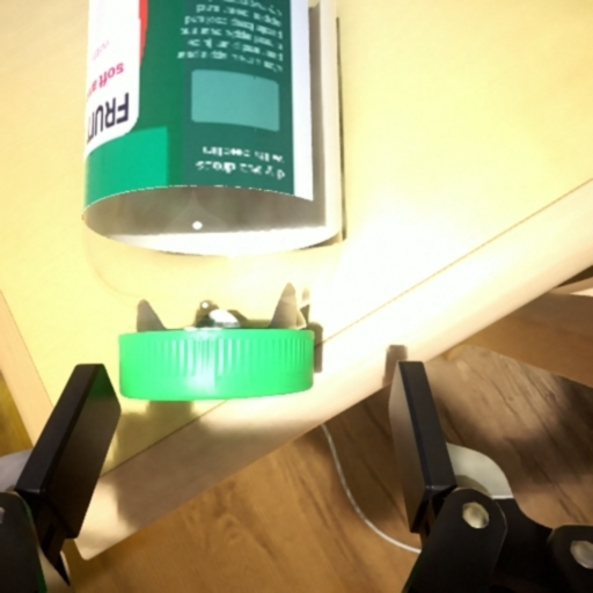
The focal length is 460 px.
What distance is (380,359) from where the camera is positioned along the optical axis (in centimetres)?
17.6

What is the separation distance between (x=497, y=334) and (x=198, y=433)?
0.939 ft

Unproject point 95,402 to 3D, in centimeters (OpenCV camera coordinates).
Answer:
(-5.2, 2.7, 11.8)

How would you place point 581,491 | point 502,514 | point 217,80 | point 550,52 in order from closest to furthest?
point 502,514, point 217,80, point 550,52, point 581,491

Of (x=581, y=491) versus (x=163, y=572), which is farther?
(x=163, y=572)

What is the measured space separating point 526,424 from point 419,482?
894 mm

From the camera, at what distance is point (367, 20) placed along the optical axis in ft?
0.621

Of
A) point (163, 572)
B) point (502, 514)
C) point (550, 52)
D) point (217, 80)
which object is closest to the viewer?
point (502, 514)

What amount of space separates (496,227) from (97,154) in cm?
13.7

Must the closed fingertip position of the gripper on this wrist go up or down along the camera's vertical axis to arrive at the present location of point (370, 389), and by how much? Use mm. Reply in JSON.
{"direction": "down", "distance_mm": 19}

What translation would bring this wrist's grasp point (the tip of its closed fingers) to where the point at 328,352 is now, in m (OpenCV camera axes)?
(0.025, 0.003, 0.039)

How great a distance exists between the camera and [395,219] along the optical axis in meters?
0.178

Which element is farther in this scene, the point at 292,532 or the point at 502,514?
the point at 292,532

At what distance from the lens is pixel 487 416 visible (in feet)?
2.898

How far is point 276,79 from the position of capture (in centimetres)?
11.8

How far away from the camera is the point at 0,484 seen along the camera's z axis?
0.098 meters

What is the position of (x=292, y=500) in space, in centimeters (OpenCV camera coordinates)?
(-0.8, 41.8, 93.8)

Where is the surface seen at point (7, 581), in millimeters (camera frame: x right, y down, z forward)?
(-49, 49, 78)

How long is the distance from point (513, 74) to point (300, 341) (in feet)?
0.444

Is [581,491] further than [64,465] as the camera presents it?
Yes

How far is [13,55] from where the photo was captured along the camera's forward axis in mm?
222

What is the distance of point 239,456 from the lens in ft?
0.611

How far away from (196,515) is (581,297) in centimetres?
92.9

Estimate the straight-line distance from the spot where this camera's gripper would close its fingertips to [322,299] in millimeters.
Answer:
51

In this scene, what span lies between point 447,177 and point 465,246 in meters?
0.027

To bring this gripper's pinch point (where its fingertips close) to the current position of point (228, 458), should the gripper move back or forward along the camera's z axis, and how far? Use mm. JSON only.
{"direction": "forward", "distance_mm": 47}

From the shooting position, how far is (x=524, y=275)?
6.67 inches
